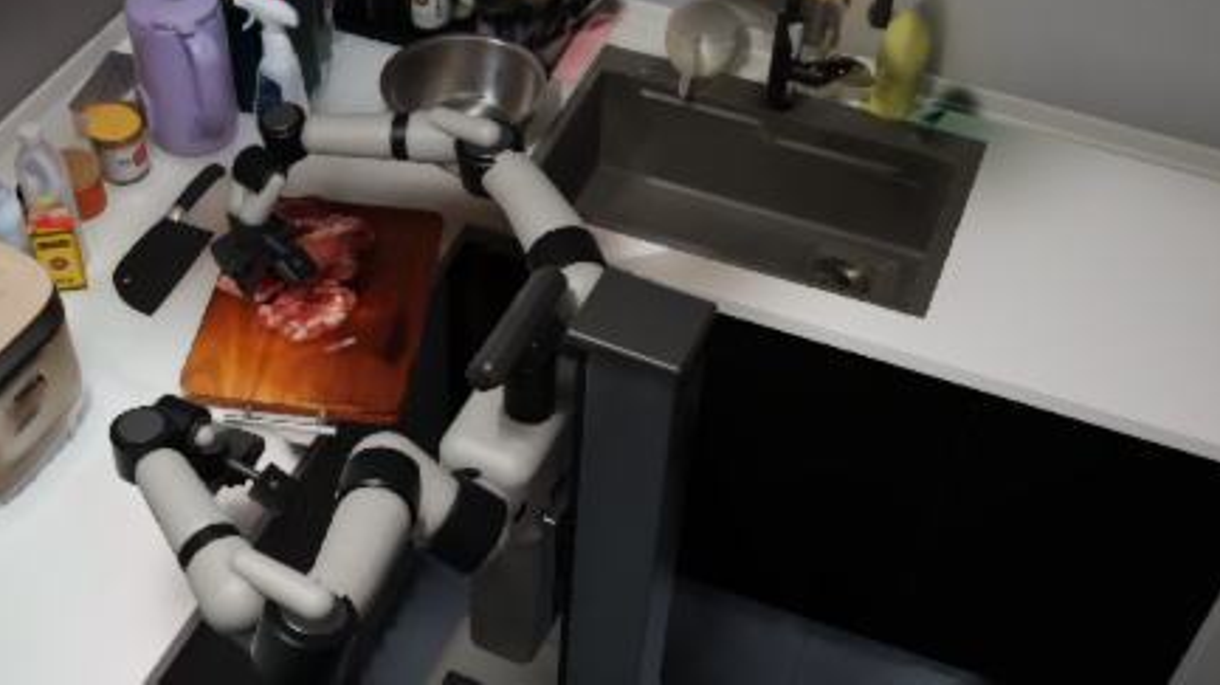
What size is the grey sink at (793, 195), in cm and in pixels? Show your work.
True span ≈ 64.9 cm
Endpoints: (560, 130), (935, 235)
Span in pixels = √((935 - 560)² + (235 - 130)²) = 389 px
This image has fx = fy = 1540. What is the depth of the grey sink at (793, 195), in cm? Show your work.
Depth = focal length × true span / span in pixels = 1540 × 64.9 / 389 = 256.9 cm
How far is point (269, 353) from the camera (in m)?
2.073
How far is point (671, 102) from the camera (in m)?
2.588
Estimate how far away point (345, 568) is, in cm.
147.1
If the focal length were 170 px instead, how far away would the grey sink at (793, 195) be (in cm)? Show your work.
Depth = focal length × true span / span in pixels = 170 × 64.9 / 389 = 28.4 cm
